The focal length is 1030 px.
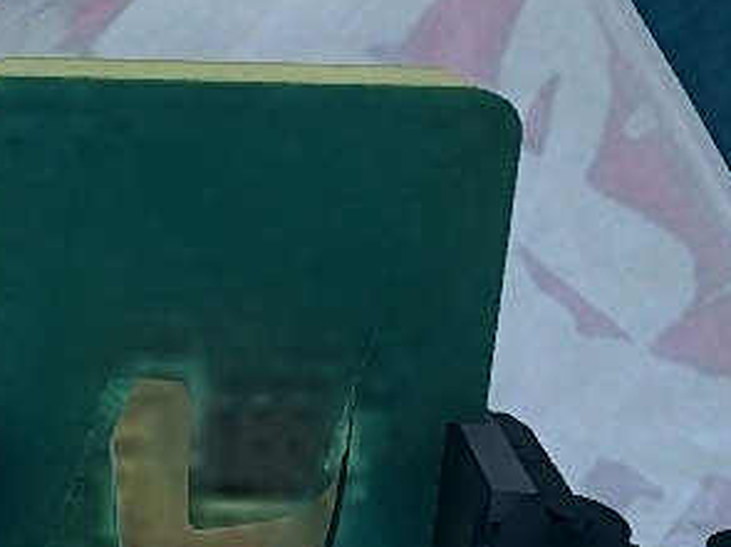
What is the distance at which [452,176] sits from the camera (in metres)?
0.127

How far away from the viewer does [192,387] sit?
0.130 meters

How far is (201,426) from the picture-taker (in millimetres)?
132

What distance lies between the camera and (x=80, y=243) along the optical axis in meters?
0.123

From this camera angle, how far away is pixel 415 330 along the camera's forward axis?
0.132 metres

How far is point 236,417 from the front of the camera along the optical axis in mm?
132

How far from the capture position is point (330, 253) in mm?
127

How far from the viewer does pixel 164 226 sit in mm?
124

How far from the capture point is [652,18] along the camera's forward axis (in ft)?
0.796

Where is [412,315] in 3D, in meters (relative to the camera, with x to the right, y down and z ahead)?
(0.005, 0.005, 0.131)
